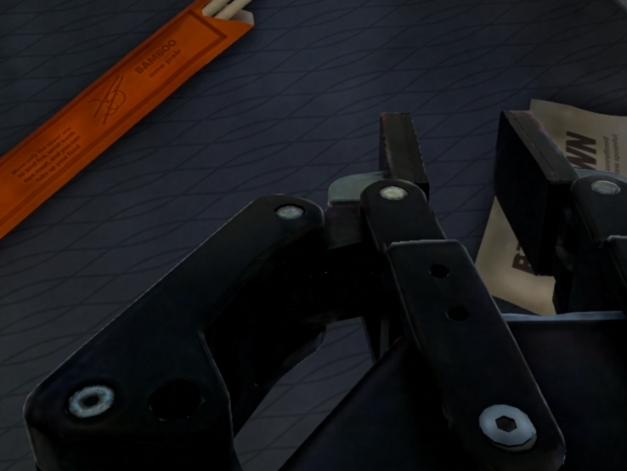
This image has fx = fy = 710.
The point at (x=4, y=266) — how much sideways and how much up or down to line up?
5.6 in left, 2.8 in down
What is the forward (approach-axis) distance from the jaw tips to the point at (x=4, y=266)?
2.1 in
